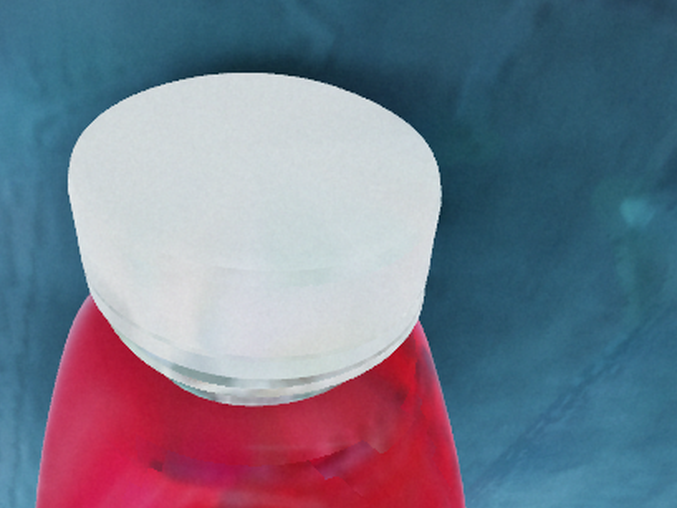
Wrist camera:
> Can you tell how far the point at (209,287) is from the camera?
6.0 centimetres
> Estimate the distance from the camera to the point at (216,475).
7.3 centimetres
> distance from the point at (216,475) to the point at (360,156)?
3.9 centimetres
> Give an estimate of the distance between the point at (312,416) and the point at (177,119).
3.8 centimetres
> how far away is the point at (177,119) from the camera in this shot
7.7 centimetres
> From where this photo was taken, how far away is the point at (312,416)?
7.6 centimetres
> Estimate how far from the lens the point at (260,313) is.
6.1 centimetres
